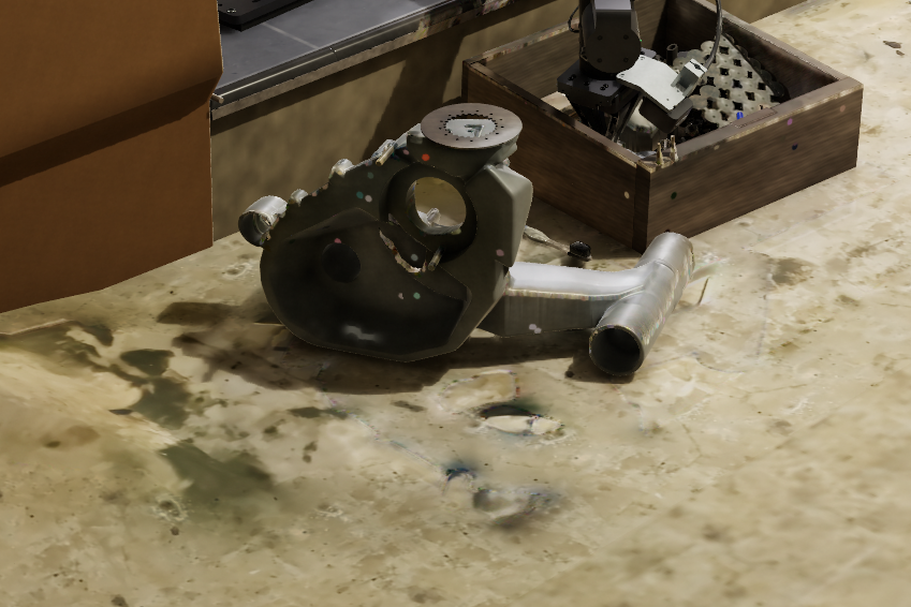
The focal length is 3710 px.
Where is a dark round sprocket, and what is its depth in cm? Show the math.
Location: (508, 124)
Opposite edges: (420, 126), (522, 126)
Size in the image = 522 - 420 = 102 px
Real size ≈ 9.5 cm
Depth = focal length * real size / size in the image = 3710 * 9.5 / 102 = 345.5 cm
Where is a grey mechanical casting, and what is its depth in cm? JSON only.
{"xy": [313, 268], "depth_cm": 363.5}
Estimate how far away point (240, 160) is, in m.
3.798
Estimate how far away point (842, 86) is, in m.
3.874
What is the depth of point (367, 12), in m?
3.896
